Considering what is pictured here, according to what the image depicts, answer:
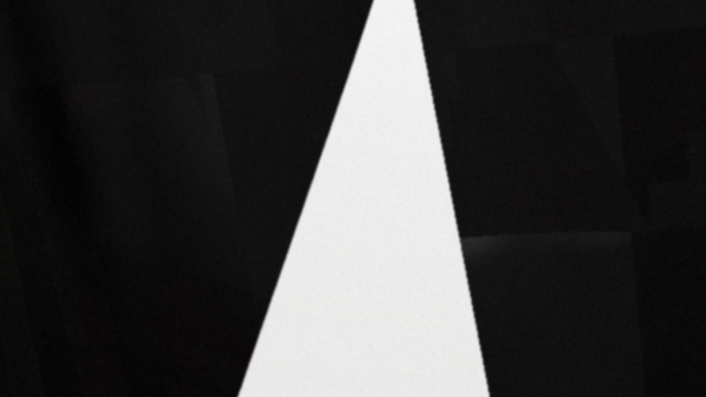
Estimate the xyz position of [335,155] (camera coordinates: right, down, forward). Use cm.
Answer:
(-0.3, -0.8, 21.2)

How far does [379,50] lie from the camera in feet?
1.31

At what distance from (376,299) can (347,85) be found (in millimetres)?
176

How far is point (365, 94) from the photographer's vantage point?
0.963ft

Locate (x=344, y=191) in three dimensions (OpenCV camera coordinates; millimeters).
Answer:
(-1, -1, 185)

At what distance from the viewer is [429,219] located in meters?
0.17

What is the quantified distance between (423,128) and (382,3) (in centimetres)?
40.0

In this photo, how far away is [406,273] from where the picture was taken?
0.14 metres

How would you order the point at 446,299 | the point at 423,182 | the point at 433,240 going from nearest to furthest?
the point at 446,299
the point at 433,240
the point at 423,182

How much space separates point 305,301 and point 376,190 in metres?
0.06

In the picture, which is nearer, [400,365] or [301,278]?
[400,365]

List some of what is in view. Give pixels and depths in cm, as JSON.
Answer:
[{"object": "white board", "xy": [340, 373], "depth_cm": 11.0}]

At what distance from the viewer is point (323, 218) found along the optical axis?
0.17 m

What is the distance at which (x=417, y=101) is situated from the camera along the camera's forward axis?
0.958ft

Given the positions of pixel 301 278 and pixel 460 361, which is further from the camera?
pixel 301 278

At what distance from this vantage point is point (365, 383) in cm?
10.9

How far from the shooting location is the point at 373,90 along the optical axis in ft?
0.99
